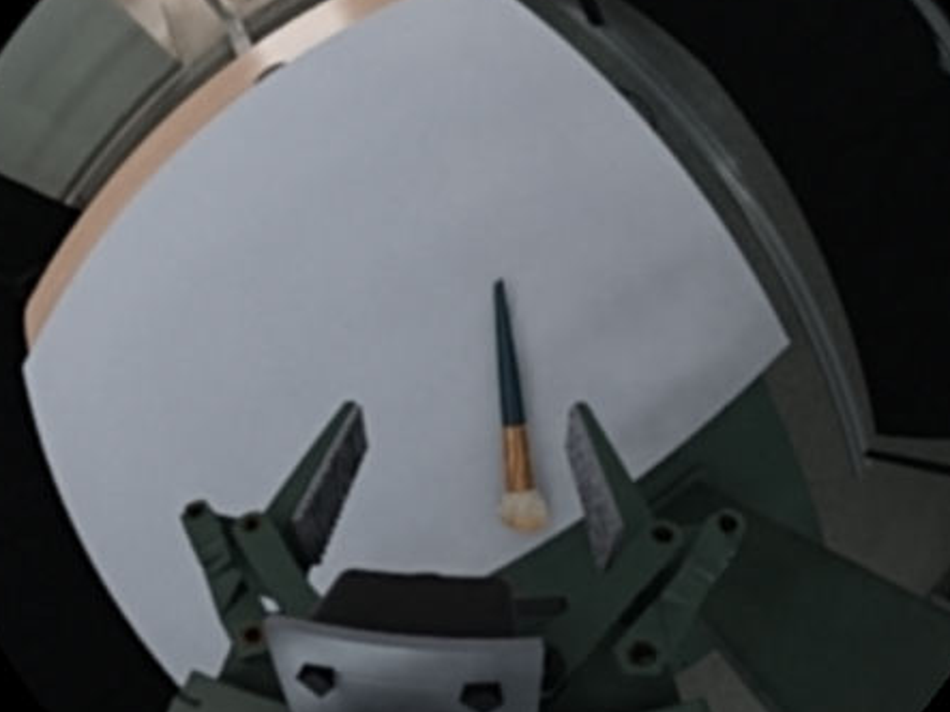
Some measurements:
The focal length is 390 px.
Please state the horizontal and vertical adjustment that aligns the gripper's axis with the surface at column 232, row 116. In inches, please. 9.6 inches left, then 7.8 inches up
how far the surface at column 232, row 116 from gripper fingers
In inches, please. Approximately 14.7 inches
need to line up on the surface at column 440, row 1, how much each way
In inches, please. 1.4 inches left, then 12.3 inches up
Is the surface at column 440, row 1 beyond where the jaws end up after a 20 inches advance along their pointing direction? No
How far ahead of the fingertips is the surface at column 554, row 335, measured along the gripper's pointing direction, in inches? Approximately 4.3 inches
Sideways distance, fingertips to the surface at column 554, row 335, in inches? 2.3 inches right
